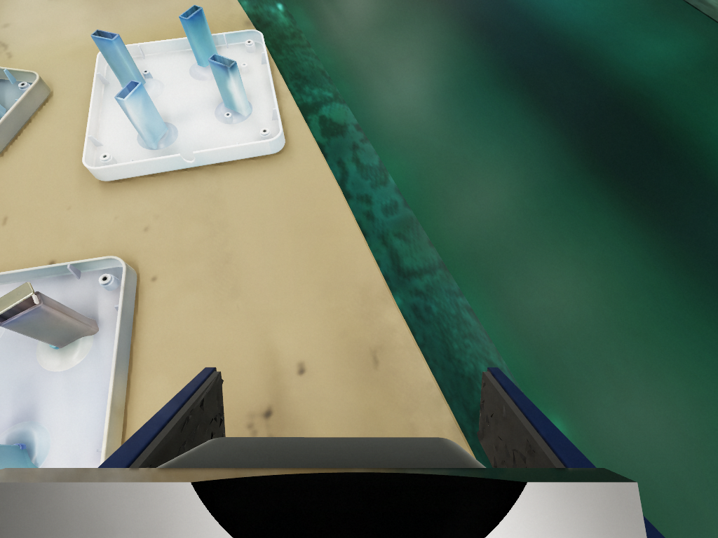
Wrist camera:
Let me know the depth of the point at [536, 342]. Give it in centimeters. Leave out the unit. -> 22.2
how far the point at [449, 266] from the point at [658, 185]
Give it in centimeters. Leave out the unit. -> 18.6
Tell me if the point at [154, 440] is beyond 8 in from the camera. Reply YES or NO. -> NO
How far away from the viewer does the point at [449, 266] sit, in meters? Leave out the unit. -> 0.246
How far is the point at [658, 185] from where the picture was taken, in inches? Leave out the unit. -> 11.1
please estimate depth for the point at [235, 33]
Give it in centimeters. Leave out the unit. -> 32.9
